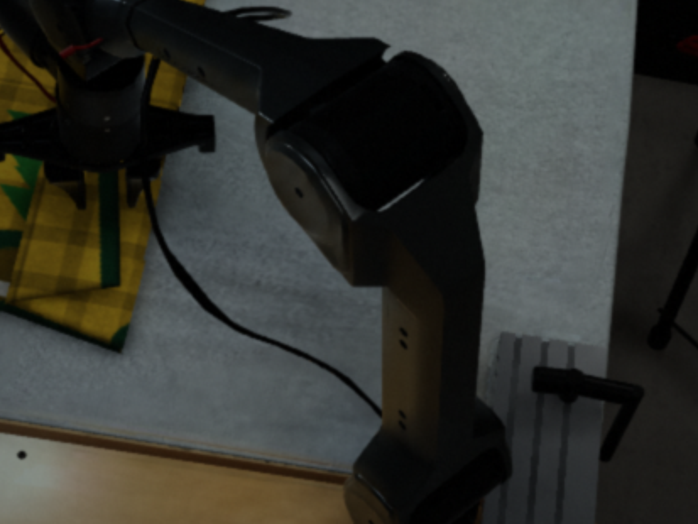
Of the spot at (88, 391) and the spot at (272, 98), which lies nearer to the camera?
The spot at (272, 98).
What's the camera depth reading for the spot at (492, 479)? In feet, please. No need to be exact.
4 ft.
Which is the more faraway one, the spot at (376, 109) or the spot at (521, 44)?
The spot at (521, 44).
